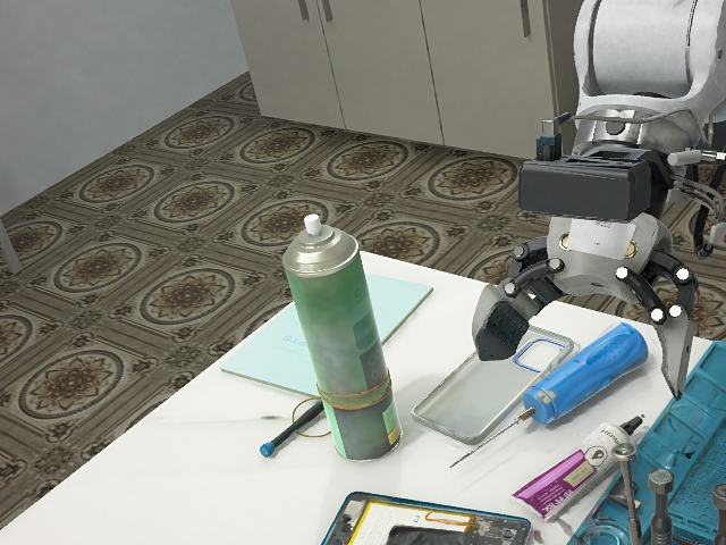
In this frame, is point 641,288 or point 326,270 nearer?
point 641,288

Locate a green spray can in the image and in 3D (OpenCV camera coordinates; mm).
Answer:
(326, 302), at (-30, 24, 812)

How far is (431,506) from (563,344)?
24.1 centimetres

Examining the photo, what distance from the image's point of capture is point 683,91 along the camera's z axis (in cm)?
66.2

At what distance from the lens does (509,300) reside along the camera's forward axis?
651mm

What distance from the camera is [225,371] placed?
106.6cm

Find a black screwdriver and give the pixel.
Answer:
(298, 425)

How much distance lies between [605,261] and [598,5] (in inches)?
7.18

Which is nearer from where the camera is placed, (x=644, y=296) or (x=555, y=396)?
(x=644, y=296)

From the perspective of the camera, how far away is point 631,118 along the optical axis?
0.610 meters

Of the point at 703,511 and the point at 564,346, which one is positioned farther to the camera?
the point at 564,346

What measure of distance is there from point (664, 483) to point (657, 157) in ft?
0.719

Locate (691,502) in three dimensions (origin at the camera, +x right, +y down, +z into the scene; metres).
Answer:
(0.260, 0.182, 0.793)

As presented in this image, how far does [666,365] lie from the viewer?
598mm

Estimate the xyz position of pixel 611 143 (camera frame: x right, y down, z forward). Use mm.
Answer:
(159, -82, 639)

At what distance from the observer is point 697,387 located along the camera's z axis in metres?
0.901

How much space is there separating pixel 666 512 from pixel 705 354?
0.282 m

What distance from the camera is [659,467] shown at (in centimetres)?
82.3

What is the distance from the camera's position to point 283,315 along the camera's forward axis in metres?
1.128
